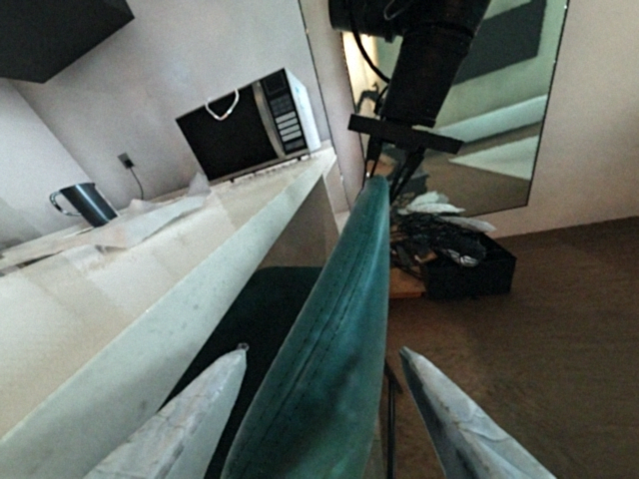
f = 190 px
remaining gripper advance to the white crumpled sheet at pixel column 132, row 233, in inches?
7.3 in

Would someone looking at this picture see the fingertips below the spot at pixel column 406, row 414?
No

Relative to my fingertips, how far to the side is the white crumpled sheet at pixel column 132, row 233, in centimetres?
Left 26.7 cm

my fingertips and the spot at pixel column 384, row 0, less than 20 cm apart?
No

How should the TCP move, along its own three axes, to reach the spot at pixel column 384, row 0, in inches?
Right 2.1 in, then up 9.2 in, then forward 3.4 in

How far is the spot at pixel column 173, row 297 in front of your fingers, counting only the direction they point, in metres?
0.018 m

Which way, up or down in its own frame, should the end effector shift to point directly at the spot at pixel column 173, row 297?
Up

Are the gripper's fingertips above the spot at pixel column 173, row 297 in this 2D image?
No

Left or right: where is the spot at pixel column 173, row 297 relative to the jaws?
Left

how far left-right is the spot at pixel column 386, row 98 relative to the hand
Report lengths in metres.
Right 0.068 m

